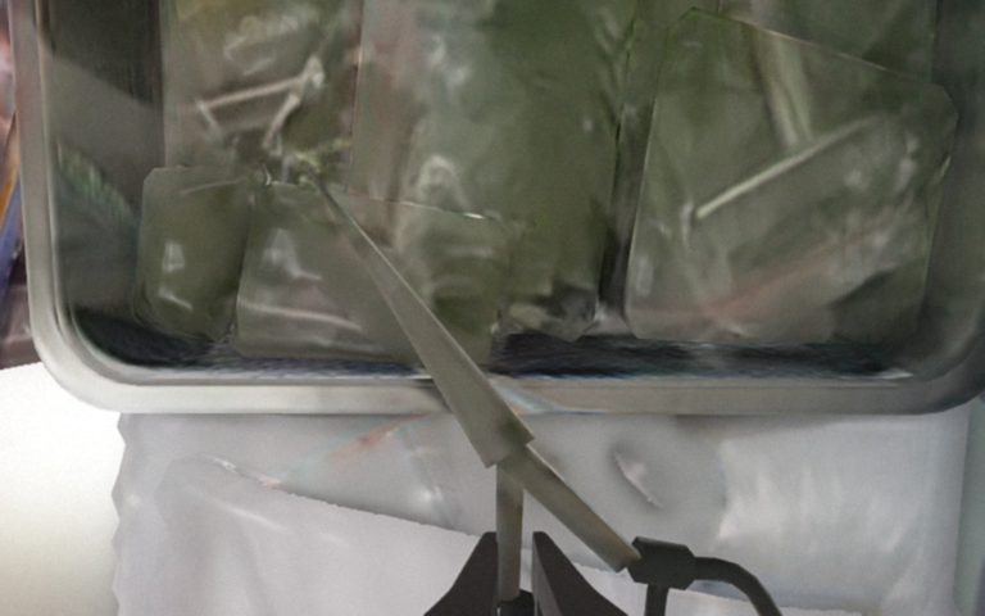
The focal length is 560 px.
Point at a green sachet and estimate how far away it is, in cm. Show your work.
Location: (790, 212)
Endpoints: (767, 342), (816, 45)
Size in the image = √((816 - 767)² + (342 - 45)²) = 301 px
Real size ≈ 9.0 cm
Distance from the camera = focal length · real size / size in the image = 560 · 9.0 / 301 = 16.7 cm
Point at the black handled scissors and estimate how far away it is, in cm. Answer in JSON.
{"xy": [509, 442], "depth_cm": 11.8}
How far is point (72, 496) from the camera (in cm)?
23.4
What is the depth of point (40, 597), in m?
0.24
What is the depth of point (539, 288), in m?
0.19
